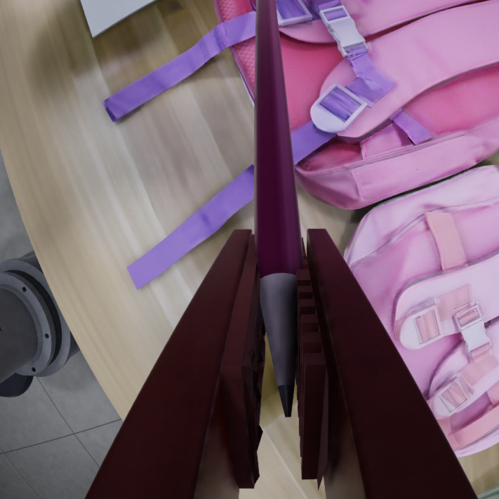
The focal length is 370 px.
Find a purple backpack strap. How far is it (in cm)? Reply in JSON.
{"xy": [237, 200], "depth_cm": 30.7}
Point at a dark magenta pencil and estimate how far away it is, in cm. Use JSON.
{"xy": [277, 206], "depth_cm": 6.2}
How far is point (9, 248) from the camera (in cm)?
109.8
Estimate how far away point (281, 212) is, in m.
0.061
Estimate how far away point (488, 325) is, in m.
0.318
